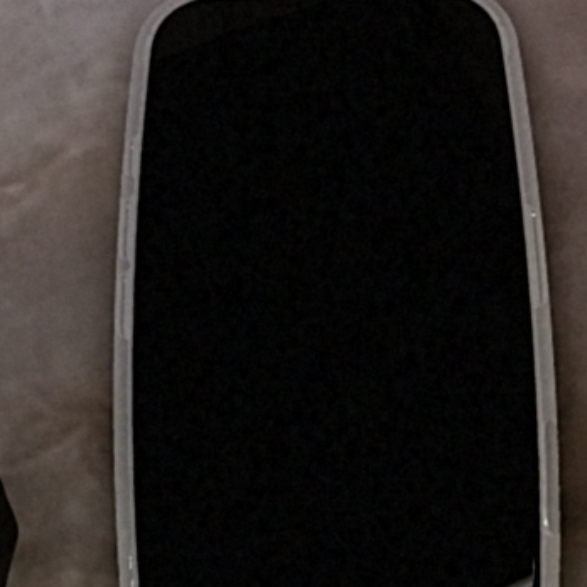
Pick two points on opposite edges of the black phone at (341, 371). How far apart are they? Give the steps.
True size ≈ 6.9 cm
Endpoints: (131, 378), (534, 366)
Size in the image = √((534 - 131)² + (378 - 366)²) = 403 px
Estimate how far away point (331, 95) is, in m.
0.120
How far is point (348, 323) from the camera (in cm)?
10.9
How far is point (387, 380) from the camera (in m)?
0.106
